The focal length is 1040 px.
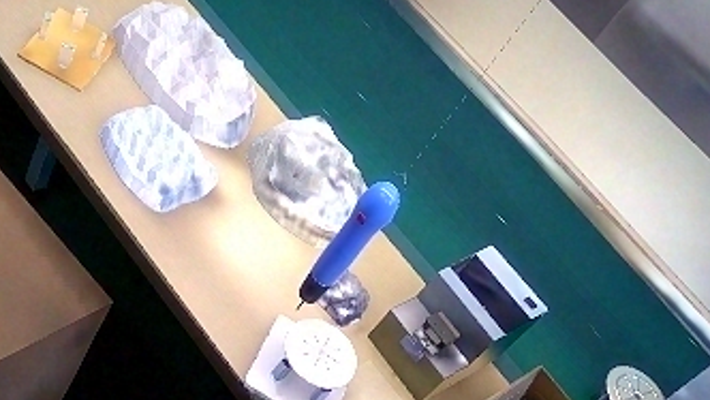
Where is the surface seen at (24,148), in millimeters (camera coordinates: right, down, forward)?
(-815, -130, 2504)

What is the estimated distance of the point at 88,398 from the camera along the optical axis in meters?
2.167

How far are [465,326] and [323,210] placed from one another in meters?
0.293

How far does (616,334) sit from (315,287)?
676 mm

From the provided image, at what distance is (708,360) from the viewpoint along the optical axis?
1911 mm

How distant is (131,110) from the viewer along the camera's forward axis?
161.5 cm

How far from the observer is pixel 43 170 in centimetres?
239.0

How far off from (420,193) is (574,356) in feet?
1.213

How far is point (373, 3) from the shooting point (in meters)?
2.138

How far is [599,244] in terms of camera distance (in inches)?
77.84

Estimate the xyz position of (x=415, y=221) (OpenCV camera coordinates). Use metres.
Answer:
(0.100, 0.036, 1.795)

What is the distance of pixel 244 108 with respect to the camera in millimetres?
1715

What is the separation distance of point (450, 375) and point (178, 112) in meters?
0.594

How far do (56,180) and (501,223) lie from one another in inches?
45.40

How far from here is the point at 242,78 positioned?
1757mm

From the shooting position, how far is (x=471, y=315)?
4.919 feet

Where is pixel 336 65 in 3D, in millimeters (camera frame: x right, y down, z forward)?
(-36, -250, 1962)
